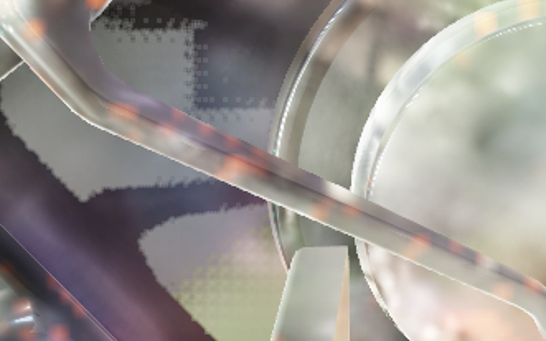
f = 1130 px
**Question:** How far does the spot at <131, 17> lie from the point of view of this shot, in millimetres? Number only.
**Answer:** 244

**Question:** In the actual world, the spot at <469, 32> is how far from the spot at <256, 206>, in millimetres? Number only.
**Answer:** 66

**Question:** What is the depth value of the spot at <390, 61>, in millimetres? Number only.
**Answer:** 238

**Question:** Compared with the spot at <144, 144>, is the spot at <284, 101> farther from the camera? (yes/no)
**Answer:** yes

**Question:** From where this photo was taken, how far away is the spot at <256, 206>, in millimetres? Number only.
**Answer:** 258

